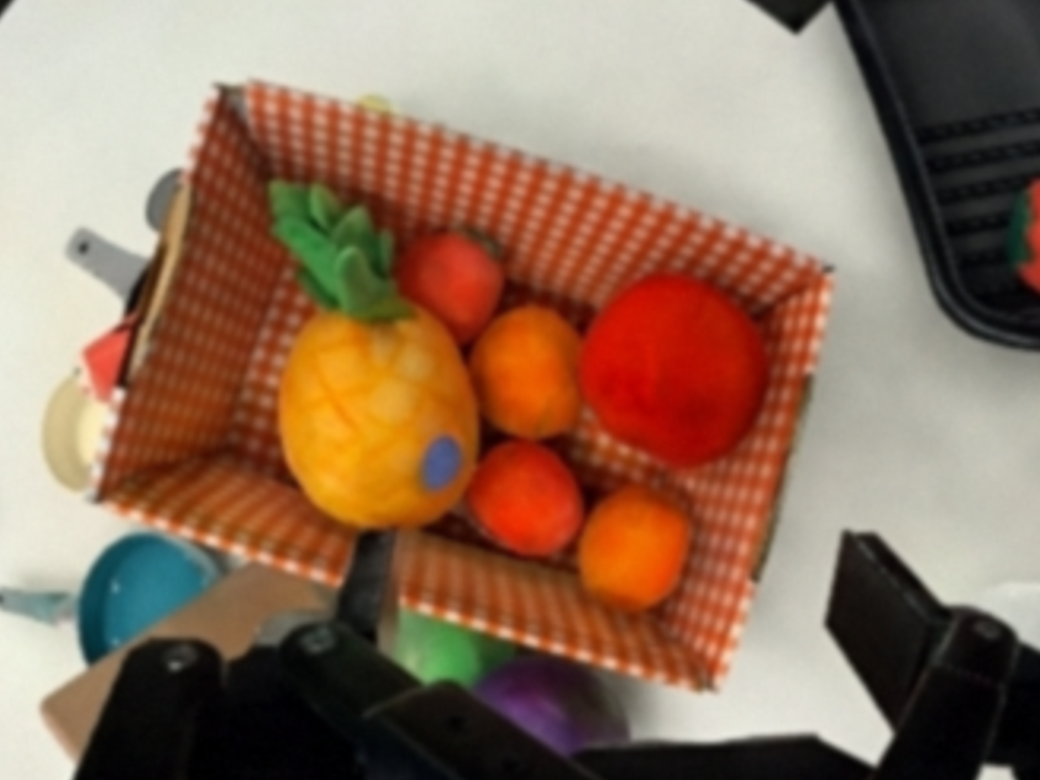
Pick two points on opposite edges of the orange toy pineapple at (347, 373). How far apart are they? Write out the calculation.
Real size ≈ 7.4 cm
Opposite edges: (279, 390), (457, 348)
Apparent size = √((457 - 279)² + (390 - 348)²) = 183 px
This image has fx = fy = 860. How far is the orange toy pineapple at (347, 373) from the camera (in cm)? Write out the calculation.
Depth = focal length × real size / apparent size = 860 × 7.4 / 183 = 34.8 cm
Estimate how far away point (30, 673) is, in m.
0.571
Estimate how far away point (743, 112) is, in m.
0.415
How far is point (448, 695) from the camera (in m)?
0.094
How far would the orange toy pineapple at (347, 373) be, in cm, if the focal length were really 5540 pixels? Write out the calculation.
Depth = focal length × real size / apparent size = 5540 × 7.4 / 183 = 224.0 cm
